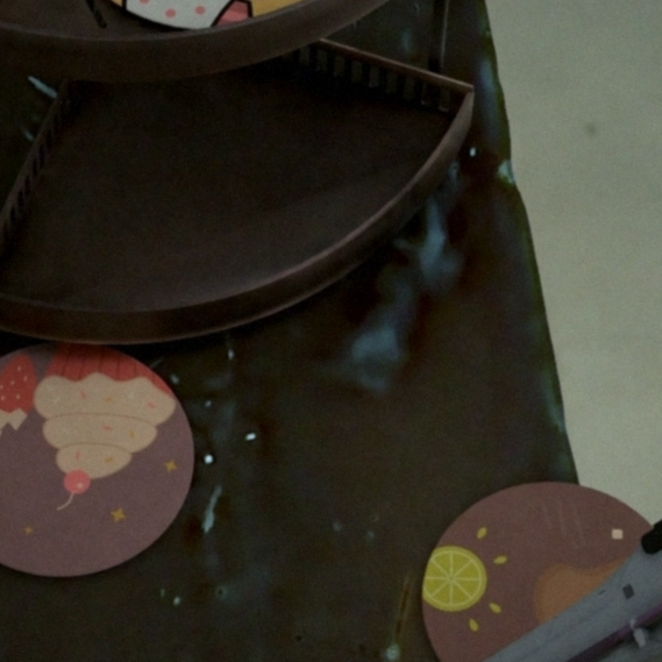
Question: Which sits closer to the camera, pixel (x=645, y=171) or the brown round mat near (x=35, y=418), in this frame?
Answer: brown round mat near (x=35, y=418)

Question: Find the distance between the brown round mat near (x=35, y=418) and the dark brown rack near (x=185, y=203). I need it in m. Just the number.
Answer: 0.17

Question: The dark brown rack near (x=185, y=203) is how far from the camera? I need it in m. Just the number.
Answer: 2.28

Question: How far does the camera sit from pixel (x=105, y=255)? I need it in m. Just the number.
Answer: 2.26

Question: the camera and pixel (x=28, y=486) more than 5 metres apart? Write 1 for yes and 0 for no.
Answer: 0

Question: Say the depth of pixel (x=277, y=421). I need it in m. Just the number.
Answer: 2.24

